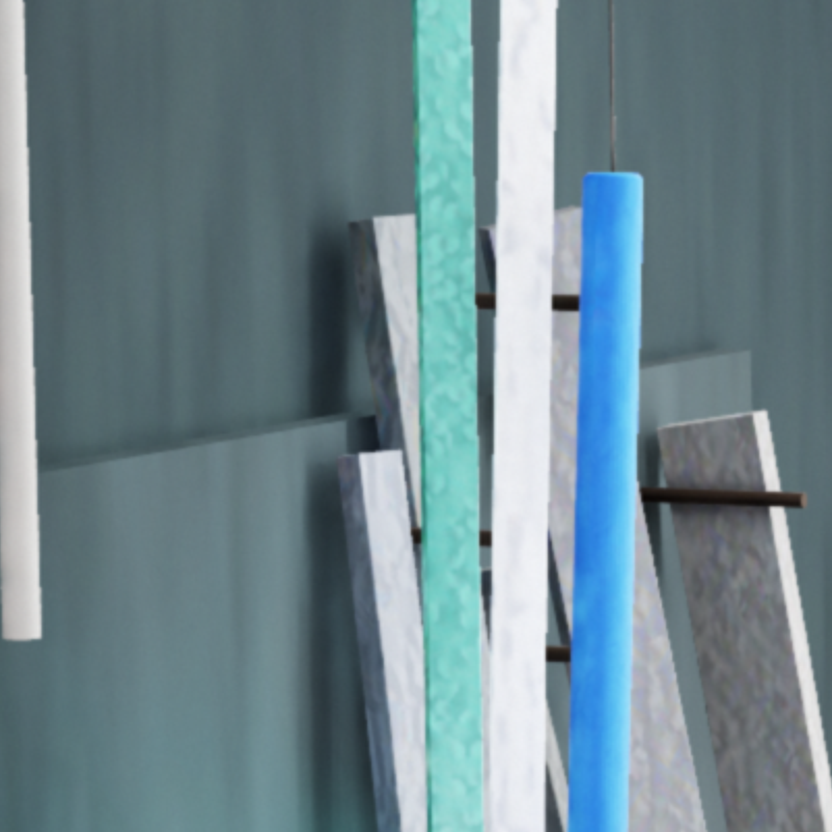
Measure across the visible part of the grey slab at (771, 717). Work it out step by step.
Actual span ≈ 10.5 cm
Endpoints: (709, 728), (819, 709)
Apparent span = √((819 - 709)² + (728 - 709)²) = 112 px
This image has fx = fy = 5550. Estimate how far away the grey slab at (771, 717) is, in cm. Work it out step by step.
Depth = focal length · actual span / apparent span = 5550 · 10.5 / 112 = 520.3 cm
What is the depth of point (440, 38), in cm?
404.3
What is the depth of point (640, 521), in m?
4.81
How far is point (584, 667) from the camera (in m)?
4.08
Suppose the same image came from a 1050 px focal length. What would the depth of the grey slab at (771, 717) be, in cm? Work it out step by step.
Depth = focal length · actual span / apparent span = 1050 · 10.5 / 112 = 98.4 cm
